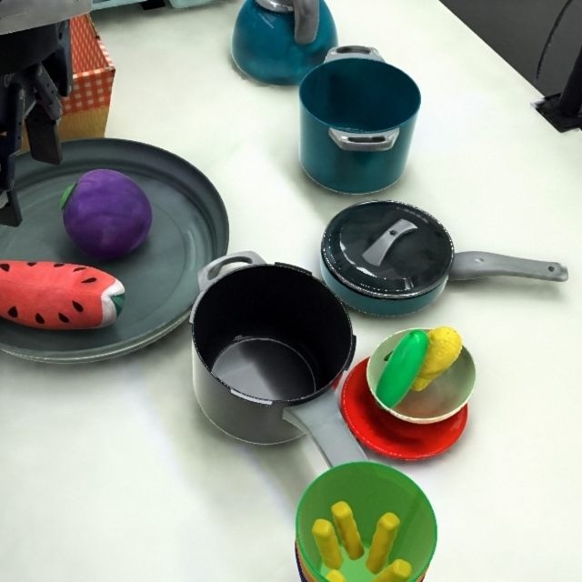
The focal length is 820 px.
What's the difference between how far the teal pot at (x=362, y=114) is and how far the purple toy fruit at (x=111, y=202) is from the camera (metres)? 0.158
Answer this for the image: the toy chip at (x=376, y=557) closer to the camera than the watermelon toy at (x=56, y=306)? yes
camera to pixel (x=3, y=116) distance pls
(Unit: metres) 0.489
